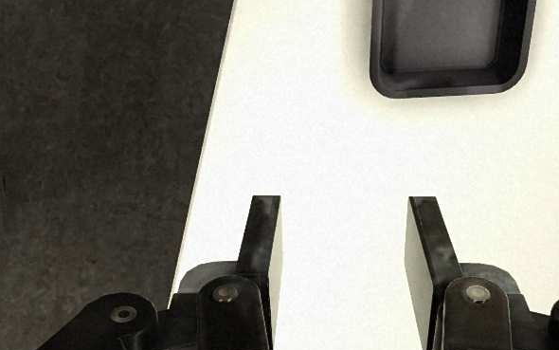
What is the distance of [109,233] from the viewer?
141.0cm

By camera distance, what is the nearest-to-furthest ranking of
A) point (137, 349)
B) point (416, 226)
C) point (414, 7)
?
point (137, 349) < point (416, 226) < point (414, 7)

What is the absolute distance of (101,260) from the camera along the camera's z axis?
1.44 m

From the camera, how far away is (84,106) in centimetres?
128.0

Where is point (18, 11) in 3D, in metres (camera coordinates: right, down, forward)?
(-0.469, -0.294, 1.190)

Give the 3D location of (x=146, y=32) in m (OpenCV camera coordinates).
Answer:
(-0.249, -0.268, 1.230)

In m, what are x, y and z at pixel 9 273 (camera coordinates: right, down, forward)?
(-0.576, 0.211, 1.425)

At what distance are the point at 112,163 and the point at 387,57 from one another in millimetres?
959

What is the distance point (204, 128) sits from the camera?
1.33 m

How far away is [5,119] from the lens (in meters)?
1.27

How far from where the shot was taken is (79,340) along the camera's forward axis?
114 mm

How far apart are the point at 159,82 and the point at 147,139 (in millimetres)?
124

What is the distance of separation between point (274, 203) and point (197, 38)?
3.702 feet

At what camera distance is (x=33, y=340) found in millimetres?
1509

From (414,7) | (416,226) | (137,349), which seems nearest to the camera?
(137,349)

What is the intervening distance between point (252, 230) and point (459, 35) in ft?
1.24

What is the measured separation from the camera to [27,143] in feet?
4.27

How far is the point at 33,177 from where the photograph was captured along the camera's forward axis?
133.4 centimetres

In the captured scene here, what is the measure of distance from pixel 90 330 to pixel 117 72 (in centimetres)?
119.5

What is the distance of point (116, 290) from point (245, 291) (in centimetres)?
141.7

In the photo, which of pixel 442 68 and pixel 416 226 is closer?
pixel 416 226
